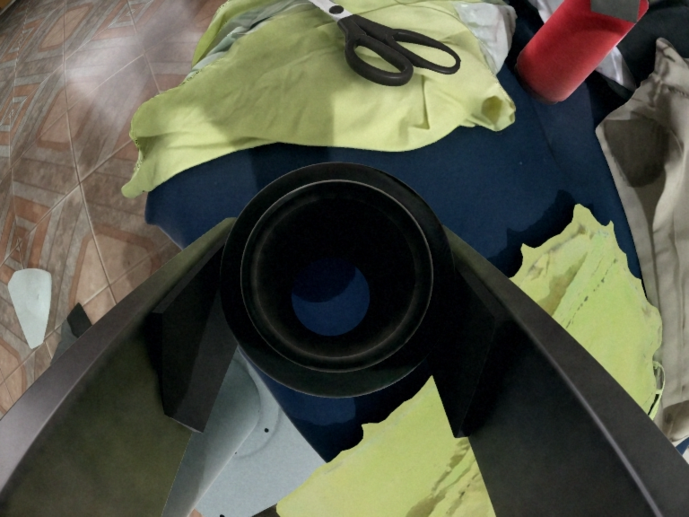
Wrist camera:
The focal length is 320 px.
Weighing the red thread cone located at (554, 51) against the black handled scissors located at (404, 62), the one closer to the hand is the black handled scissors.
